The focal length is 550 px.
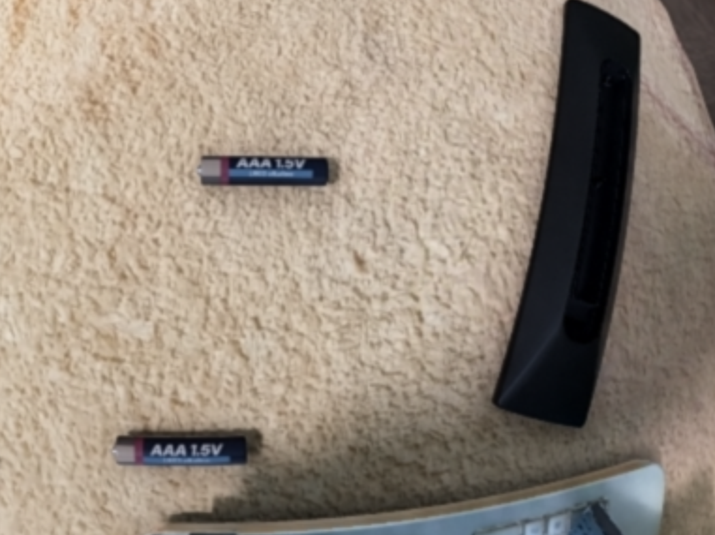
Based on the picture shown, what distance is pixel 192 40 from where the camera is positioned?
0.187 meters

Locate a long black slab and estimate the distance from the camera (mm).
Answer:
(567, 363), 196 mm

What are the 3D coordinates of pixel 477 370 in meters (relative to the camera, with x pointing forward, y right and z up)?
(0.204, 0.046, -0.039)

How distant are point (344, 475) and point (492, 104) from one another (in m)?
0.152

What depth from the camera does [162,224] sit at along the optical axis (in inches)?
7.09

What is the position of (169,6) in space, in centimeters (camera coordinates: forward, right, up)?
(18.6, -6.9, 10.0)

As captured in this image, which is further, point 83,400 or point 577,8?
point 577,8

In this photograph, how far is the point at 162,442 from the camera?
16.7 cm

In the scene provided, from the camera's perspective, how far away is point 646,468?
0.669ft

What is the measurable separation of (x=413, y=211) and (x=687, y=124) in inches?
6.36

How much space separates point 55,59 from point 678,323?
289 mm

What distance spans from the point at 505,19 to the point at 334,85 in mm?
87

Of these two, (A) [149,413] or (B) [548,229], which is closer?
(A) [149,413]

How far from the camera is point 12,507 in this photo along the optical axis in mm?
160

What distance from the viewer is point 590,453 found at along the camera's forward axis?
0.215 metres

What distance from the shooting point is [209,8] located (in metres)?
0.189

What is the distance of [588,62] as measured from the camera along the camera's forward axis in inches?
8.33
